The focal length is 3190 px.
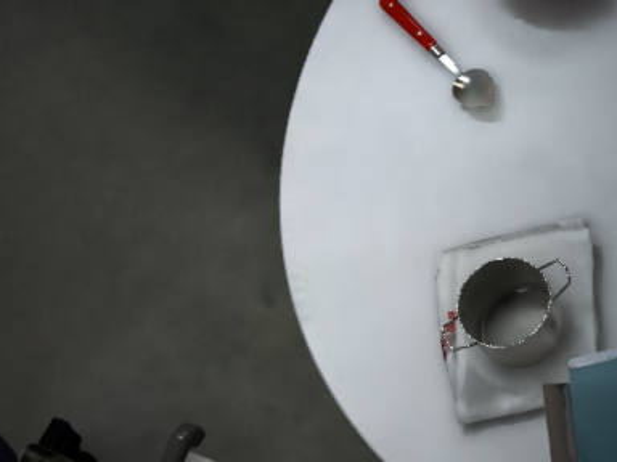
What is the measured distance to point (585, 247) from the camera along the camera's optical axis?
10.058 feet

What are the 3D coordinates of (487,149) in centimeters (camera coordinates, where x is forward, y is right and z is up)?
(316.7, 17.8, 8.1)

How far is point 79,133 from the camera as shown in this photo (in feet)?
13.956

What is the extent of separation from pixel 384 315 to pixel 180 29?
121.2 centimetres

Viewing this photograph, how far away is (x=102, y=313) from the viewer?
4.129 meters

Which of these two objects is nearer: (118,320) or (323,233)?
(323,233)

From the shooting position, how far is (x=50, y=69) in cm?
431.2

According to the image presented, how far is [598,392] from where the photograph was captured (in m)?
2.819

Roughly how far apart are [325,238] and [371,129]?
0.408 feet

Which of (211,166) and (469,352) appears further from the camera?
(211,166)

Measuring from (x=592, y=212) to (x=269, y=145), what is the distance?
109.9 cm

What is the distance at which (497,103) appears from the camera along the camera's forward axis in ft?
10.446

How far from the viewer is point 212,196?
4.142 meters

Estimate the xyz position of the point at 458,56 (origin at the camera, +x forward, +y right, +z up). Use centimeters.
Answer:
(322.1, 15.2, 17.6)

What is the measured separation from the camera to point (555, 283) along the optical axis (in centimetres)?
306.5

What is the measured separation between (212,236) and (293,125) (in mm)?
876
